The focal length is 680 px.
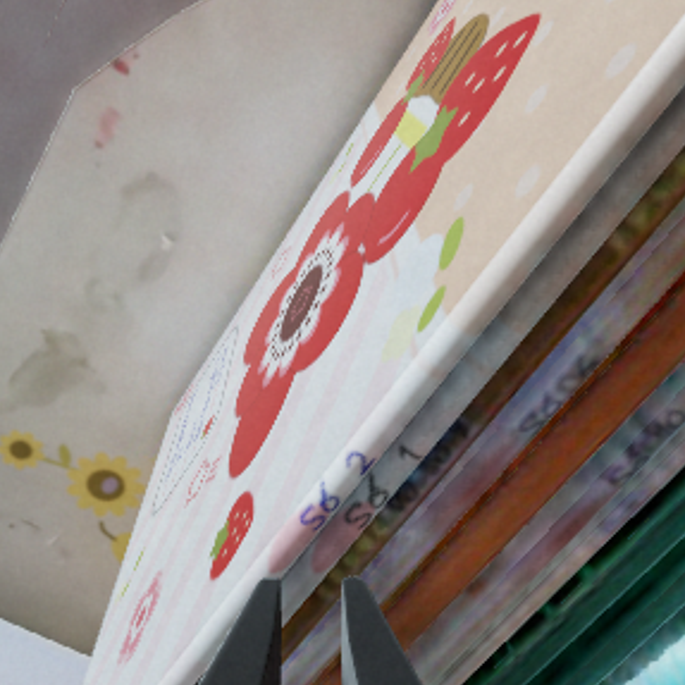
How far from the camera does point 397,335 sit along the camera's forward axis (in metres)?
0.112

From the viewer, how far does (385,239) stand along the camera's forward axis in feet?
0.465

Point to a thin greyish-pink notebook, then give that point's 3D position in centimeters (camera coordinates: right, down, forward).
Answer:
[531, 600], at (3.3, 4.4, 13.0)

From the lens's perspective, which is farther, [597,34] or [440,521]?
[440,521]

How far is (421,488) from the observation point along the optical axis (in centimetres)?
11.7

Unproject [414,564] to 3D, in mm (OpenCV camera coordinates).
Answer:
(12, 38, 127)

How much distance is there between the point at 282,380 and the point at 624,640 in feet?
0.270

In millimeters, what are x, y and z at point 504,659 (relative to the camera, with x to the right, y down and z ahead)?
(30, 57, 137)

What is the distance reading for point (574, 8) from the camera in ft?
0.355

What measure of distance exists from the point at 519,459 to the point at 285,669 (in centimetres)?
6.3

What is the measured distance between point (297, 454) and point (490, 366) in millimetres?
43

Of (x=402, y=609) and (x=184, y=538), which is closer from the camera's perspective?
(x=402, y=609)

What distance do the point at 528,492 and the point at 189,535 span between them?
87 mm

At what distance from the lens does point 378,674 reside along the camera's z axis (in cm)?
8.2

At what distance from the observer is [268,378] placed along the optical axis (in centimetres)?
17.5

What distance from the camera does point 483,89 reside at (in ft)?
0.428

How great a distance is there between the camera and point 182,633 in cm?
14.0

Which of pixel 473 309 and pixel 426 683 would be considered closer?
pixel 473 309
